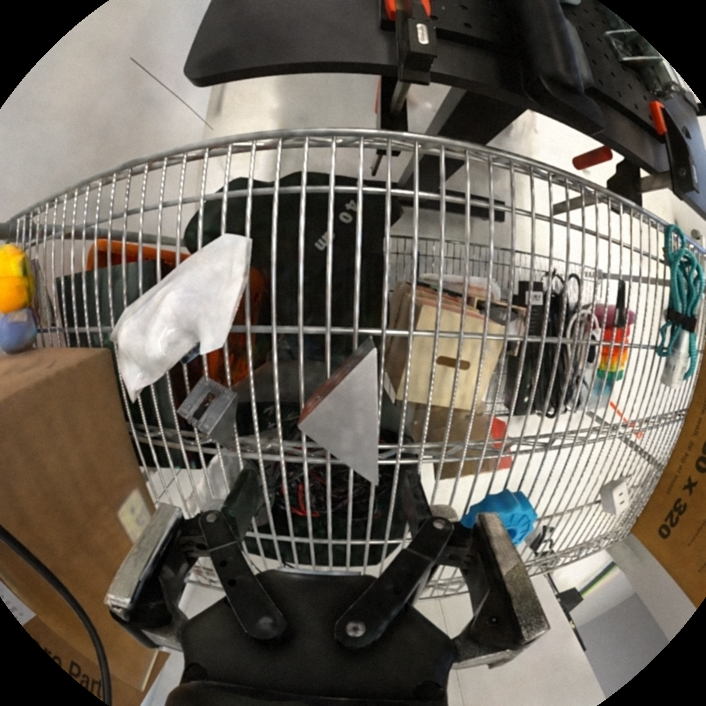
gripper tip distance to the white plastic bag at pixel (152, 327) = 5.5in
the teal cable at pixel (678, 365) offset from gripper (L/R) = Right by 14.7in
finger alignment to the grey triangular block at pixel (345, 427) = Right by 0.3in and up by 0.4in
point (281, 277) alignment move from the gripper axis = Left by 4.5in and up by 4.2in
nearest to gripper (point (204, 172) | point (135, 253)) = Point (204, 172)
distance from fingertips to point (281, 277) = 16.3in
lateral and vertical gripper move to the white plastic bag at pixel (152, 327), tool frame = Left by 4.4in and up by 3.2in
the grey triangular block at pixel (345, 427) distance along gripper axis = 1.4in
